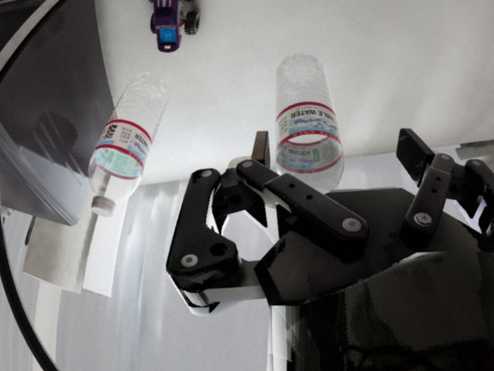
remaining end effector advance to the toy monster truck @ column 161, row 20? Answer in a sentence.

The toy monster truck @ column 161, row 20 lies ahead of the gripper tips, along the gripper axis, by 0.089 m.

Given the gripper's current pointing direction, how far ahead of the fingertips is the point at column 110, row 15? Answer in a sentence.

Ignoring sideways offset, the point at column 110, row 15 is ahead of the fingertips along the tool axis by 0.130 m.

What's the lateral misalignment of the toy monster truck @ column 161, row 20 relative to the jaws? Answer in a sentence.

The left-right offset of the toy monster truck @ column 161, row 20 with respect to the end effector is 0.150 m to the left.

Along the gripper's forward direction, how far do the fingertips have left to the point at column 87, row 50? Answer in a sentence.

Projected onto the approach axis, the distance from the fingertips to the point at column 87, row 50 comes to 0.084 m.

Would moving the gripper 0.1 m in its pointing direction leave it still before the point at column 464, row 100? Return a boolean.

true

